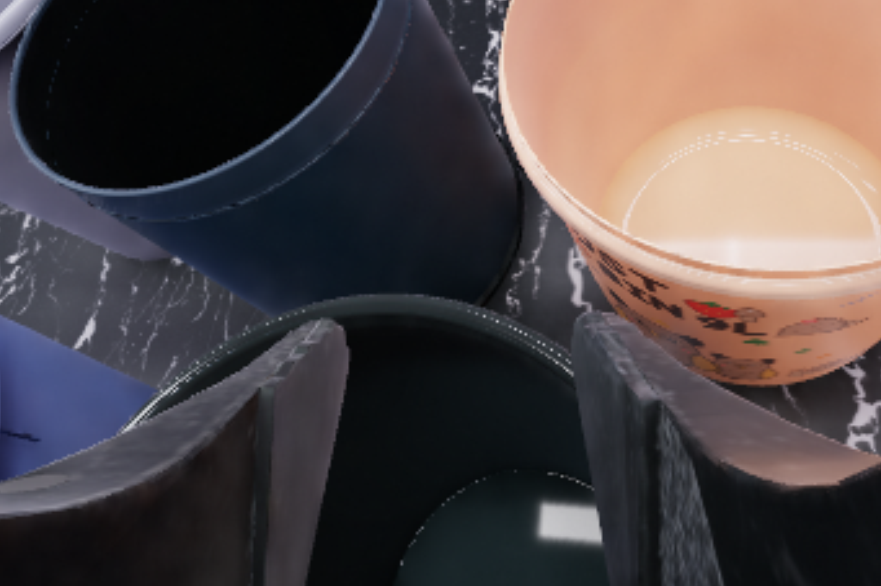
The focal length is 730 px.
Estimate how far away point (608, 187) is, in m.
0.546
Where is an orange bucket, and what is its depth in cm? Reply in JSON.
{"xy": [791, 112], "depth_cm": 53.6}
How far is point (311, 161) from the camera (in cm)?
34.6
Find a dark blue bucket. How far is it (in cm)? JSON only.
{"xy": [275, 50], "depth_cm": 56.2}
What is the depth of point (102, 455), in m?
0.081
